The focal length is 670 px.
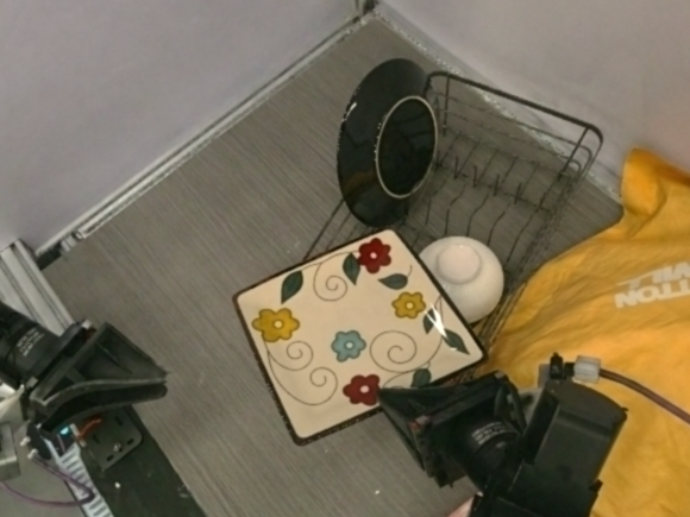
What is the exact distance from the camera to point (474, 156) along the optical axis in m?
1.054

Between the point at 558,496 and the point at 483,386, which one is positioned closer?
the point at 558,496

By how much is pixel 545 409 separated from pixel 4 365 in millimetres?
467

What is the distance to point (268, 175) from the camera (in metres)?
1.069

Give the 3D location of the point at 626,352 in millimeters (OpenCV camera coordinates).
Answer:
(295, 101, 767)

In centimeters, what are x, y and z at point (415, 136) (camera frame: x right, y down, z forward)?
(9.1, -16.4, 92.9)

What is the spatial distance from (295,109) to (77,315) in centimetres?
48.3

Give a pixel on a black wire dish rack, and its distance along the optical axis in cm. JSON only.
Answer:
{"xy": [438, 151], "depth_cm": 95.1}

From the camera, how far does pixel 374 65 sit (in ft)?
3.748

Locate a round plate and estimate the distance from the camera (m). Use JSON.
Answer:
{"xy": [397, 142], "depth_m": 0.902}

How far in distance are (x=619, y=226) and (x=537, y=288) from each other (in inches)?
5.55

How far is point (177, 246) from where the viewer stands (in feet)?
3.370

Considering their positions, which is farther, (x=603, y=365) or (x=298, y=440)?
(x=603, y=365)

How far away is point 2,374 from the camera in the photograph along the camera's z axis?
1.929ft

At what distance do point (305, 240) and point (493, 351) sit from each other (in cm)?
31.4

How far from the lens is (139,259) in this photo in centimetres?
102.2

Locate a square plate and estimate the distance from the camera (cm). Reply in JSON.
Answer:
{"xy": [319, 366], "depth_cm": 71.4}

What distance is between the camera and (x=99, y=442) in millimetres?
901

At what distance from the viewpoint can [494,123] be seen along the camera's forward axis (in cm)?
107.6
